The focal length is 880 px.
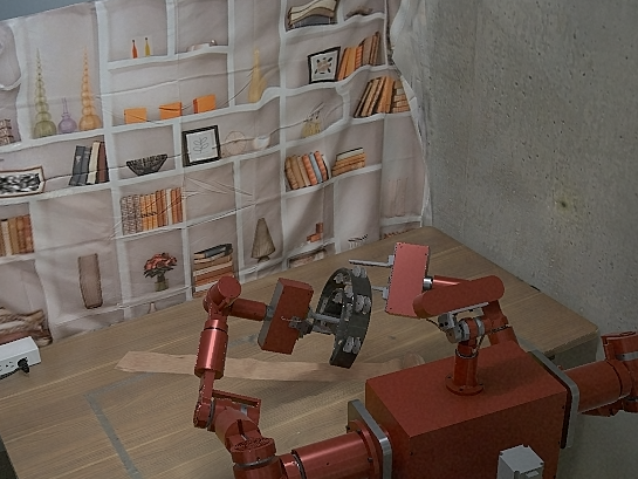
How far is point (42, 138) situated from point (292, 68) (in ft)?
2.39

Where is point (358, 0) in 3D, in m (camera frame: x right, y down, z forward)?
(0.113, -0.678, 2.513)

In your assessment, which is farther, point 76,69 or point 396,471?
point 76,69

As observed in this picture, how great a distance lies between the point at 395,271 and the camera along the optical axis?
6.597 ft

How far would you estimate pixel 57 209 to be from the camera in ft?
7.22

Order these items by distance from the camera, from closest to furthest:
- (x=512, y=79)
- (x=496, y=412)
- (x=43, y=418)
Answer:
1. (x=496, y=412)
2. (x=43, y=418)
3. (x=512, y=79)

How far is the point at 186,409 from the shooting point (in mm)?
2091

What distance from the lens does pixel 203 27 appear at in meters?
2.26

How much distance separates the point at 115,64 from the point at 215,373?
0.84m

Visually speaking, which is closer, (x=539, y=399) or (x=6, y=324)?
(x=539, y=399)

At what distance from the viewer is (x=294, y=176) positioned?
2.62 meters

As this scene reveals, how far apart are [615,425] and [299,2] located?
1.43 meters

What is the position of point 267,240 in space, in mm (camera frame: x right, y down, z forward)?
(-153, 3, 2625)

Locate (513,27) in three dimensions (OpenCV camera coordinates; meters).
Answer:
(0.520, -0.567, 2.377)

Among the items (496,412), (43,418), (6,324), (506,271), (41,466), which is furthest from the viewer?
(506,271)

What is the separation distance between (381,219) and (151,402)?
40.86 inches

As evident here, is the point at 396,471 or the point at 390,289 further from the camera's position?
the point at 390,289

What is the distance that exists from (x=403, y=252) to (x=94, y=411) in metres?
0.82

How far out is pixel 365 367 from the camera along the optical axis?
2223mm

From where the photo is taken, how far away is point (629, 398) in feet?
5.53

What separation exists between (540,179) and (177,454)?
1217 mm

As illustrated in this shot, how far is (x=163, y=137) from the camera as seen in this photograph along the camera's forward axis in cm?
230.6

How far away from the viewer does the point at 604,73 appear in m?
2.14
